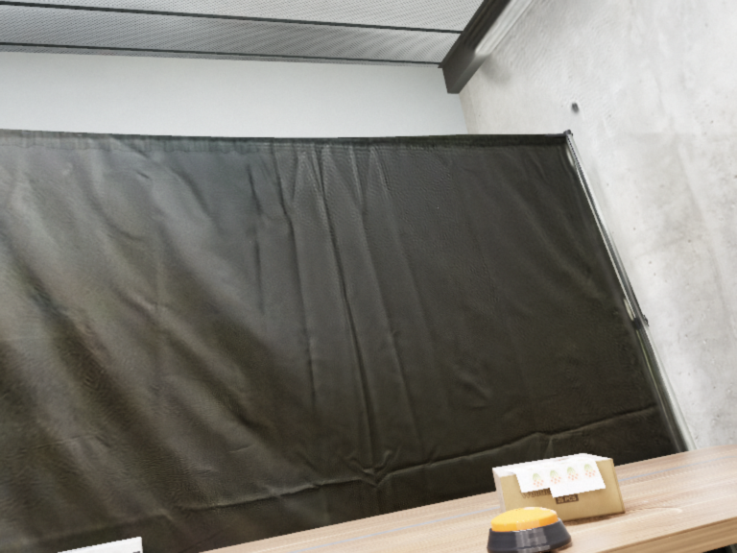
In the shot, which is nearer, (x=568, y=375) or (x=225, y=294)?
(x=225, y=294)

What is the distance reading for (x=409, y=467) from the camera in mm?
1379

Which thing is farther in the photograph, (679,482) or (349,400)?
(349,400)

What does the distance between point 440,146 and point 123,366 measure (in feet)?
2.982

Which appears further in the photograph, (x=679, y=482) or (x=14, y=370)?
(x=14, y=370)

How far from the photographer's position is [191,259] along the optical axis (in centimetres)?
133.4

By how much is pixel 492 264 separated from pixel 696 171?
1.774ft

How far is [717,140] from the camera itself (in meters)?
1.524

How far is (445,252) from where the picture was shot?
154.7 cm

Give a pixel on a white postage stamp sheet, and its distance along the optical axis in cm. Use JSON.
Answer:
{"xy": [538, 475], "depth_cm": 81.9}

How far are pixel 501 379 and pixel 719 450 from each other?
19.42 inches

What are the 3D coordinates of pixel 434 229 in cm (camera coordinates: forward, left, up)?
(155.6, -15.6, 11.0)

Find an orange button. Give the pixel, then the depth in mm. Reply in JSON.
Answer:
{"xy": [531, 530], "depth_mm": 668}

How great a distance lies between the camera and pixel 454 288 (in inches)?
59.96

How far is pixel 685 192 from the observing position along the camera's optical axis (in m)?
1.619

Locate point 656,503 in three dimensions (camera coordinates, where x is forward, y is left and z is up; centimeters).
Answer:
(85.9, -37.7, -29.7)

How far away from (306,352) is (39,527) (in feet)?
1.865

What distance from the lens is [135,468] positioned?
3.983ft

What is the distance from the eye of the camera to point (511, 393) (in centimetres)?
148.9
